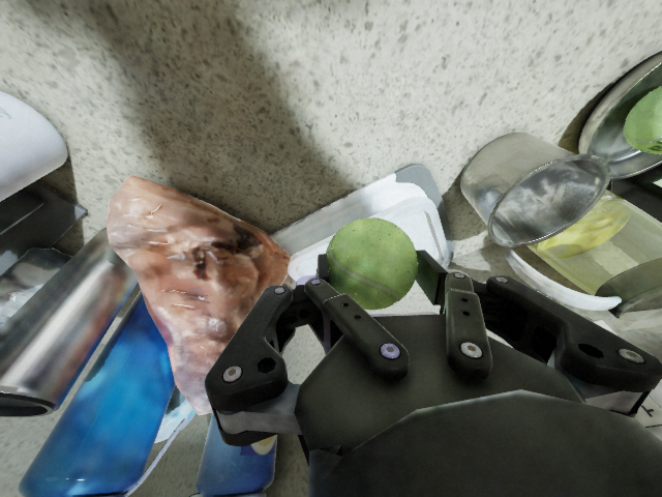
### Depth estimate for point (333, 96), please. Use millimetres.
~218 mm

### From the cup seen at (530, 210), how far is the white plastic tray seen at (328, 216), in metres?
~0.243 m

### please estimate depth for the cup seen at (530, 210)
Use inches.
~10.9 in

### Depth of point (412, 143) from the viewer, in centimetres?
~25.4 cm

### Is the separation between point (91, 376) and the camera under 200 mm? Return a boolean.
False

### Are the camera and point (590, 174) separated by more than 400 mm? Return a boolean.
False

